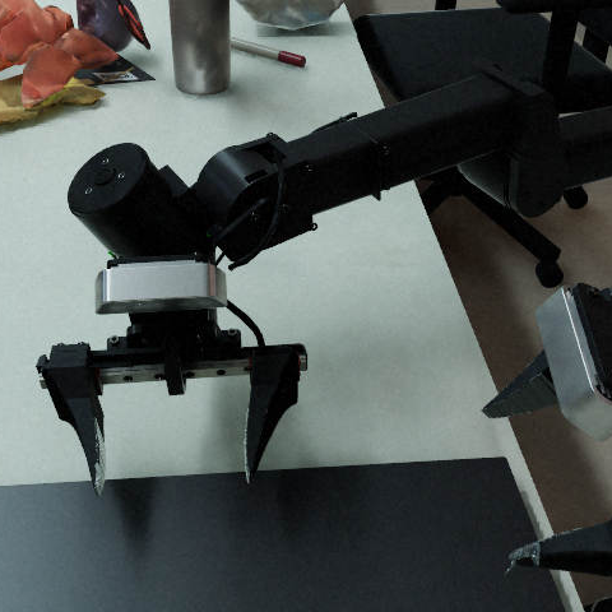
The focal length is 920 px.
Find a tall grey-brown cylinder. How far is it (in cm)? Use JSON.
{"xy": [193, 24], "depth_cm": 109.7}
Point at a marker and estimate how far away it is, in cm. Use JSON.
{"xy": [250, 47], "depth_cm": 126.1}
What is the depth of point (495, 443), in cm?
68.0
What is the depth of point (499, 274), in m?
2.184
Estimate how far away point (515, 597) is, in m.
0.540
